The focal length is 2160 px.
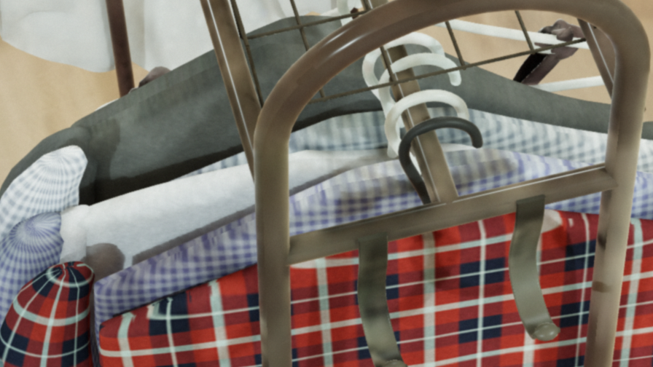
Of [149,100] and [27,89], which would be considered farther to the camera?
[27,89]

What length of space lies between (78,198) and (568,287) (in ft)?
1.097

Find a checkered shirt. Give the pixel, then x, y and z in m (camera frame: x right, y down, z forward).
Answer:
[42, 180], at (-0.189, -0.002, 1.435)

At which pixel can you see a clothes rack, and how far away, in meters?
(620, 43), 1.161 meters

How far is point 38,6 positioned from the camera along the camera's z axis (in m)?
2.342

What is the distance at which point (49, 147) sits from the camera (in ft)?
4.877

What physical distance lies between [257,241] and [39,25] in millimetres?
1173

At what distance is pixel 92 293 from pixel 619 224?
1.276 feet

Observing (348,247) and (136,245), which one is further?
(136,245)

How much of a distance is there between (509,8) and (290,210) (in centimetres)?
30.9

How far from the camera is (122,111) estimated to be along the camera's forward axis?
147.4cm

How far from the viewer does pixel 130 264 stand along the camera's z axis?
1.477 meters

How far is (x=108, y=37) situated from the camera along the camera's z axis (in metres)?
2.401

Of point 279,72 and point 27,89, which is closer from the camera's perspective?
point 279,72

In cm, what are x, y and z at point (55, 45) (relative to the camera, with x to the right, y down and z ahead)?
(-30.1, -15.3, 239.1)

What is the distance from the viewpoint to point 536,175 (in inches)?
54.36

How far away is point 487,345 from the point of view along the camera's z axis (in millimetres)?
1494

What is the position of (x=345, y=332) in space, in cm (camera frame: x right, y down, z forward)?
(1.3, 10.0, 144.9)

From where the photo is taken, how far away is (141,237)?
145.4 centimetres
